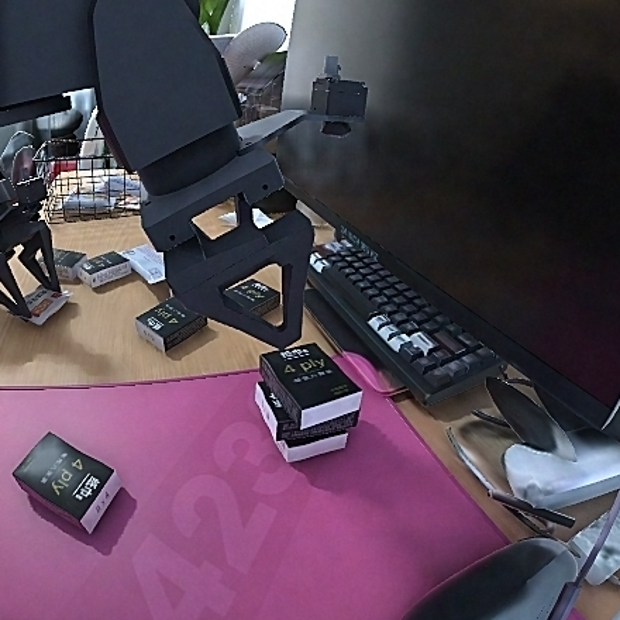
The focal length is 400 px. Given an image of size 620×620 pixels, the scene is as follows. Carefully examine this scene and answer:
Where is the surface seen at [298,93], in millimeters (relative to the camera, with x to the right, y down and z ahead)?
(-24, -288, 480)

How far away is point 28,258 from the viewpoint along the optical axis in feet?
1.34

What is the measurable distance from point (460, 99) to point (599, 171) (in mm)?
118

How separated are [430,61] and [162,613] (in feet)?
1.34

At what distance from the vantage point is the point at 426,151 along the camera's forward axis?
0.27m

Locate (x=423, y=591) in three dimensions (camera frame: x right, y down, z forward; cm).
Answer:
(5.7, 17.5, 19.5)

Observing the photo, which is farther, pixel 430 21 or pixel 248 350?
pixel 248 350

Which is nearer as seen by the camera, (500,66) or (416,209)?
(500,66)

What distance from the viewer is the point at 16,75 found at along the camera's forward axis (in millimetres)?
113

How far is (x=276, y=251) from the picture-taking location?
0.547ft

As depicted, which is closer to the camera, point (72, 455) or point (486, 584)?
point (486, 584)

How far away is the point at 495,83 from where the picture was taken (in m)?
0.20

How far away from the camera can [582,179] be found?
6.38 inches

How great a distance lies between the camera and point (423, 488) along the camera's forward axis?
26.5 centimetres

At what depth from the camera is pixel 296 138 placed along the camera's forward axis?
501 millimetres

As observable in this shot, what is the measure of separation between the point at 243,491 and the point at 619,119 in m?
0.32

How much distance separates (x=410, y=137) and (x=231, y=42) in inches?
29.60
